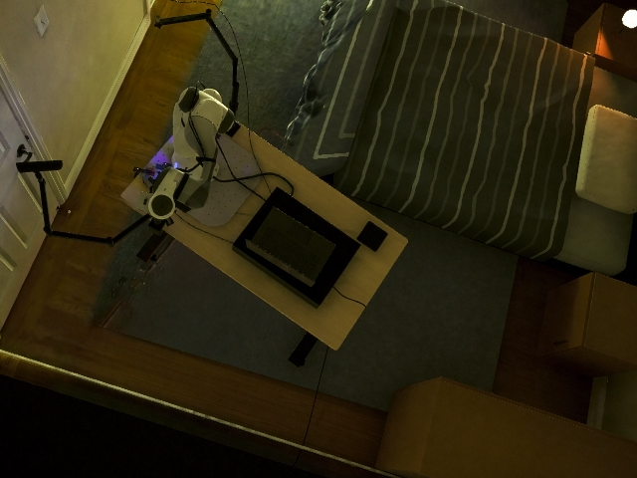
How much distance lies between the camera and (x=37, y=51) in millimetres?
2830

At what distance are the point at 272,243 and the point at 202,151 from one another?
0.791m

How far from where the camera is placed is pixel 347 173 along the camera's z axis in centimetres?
382.6

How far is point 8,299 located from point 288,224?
165.8 centimetres

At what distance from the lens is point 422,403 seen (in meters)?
3.265

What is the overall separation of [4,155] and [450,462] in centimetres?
241.7

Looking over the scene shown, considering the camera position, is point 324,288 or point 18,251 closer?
point 324,288

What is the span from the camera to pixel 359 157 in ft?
12.668

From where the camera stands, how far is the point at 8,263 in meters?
3.377

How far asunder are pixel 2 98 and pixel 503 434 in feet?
8.687

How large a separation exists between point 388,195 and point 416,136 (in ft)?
1.336

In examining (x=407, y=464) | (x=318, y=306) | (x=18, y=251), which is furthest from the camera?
(x=18, y=251)

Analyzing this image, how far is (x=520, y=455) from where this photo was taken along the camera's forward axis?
10.116 ft

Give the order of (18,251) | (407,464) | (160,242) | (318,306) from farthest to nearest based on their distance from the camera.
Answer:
(160,242)
(18,251)
(407,464)
(318,306)

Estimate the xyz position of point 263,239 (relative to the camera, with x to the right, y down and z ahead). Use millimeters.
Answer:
(-249, 2, 2973)

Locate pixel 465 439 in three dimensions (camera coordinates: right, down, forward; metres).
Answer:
(0.681, 0.931, 3.059)

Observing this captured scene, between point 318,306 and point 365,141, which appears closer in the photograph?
point 318,306

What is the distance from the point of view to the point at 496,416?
10.230 ft

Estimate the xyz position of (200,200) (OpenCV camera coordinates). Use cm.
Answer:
(-39.9, -13.0, 222.7)

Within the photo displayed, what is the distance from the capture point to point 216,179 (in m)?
3.074

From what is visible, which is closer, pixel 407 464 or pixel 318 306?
pixel 318 306

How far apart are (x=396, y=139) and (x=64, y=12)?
6.330 feet

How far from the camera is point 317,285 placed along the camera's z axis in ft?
9.746
